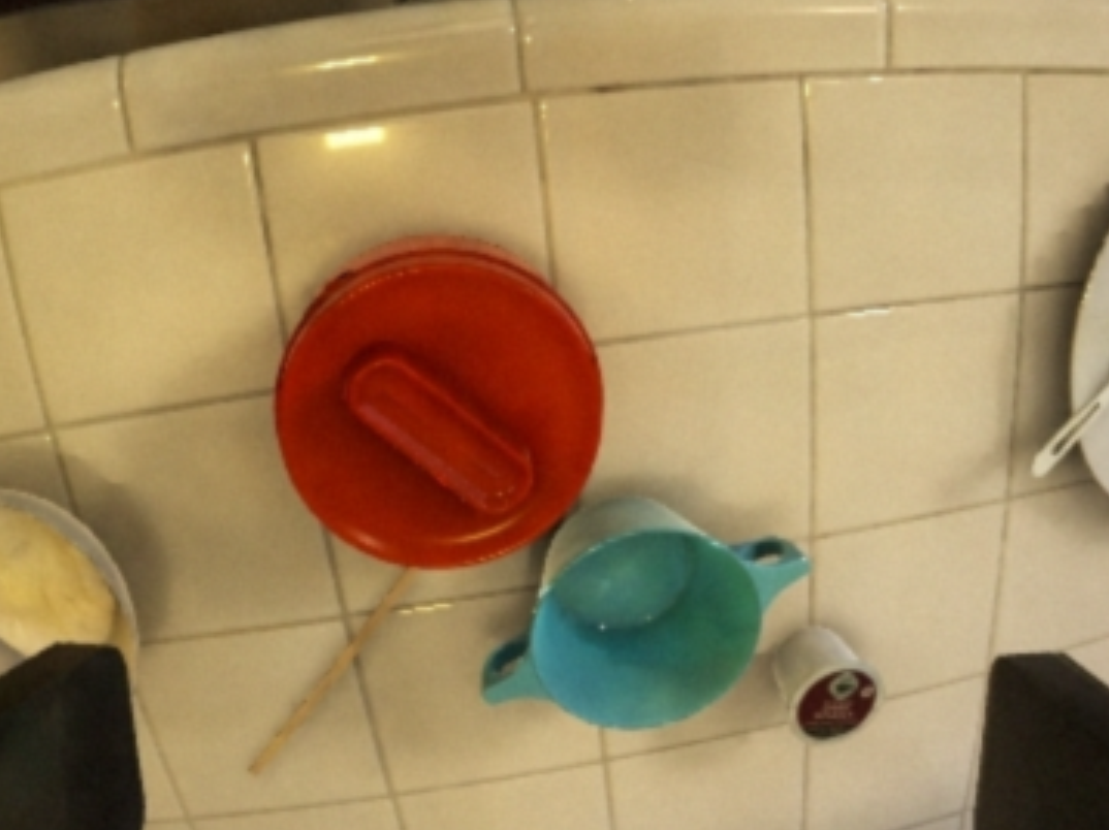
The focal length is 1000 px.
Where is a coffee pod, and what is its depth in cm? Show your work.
Position in the image: (803, 670)
Opposite edges: (786, 721), (854, 653)
Span in pixels = √((854 - 786)² + (721 - 653)²) = 96 px
True span ≈ 4.6 cm
Depth = focal length · true span / span in pixels = 1000 · 4.6 / 96 = 47.9 cm
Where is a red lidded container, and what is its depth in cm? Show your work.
Position in the image: (481, 397)
Opposite edges: (366, 554), (516, 254)
Span in pixels = √((516 - 366)² + (554 - 254)²) = 335 px
True span ≈ 12.4 cm
Depth = focal length · true span / span in pixels = 1000 · 12.4 / 335 = 37.0 cm
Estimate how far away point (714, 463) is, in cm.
44.9
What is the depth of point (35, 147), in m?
0.34
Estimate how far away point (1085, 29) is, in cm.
40.2
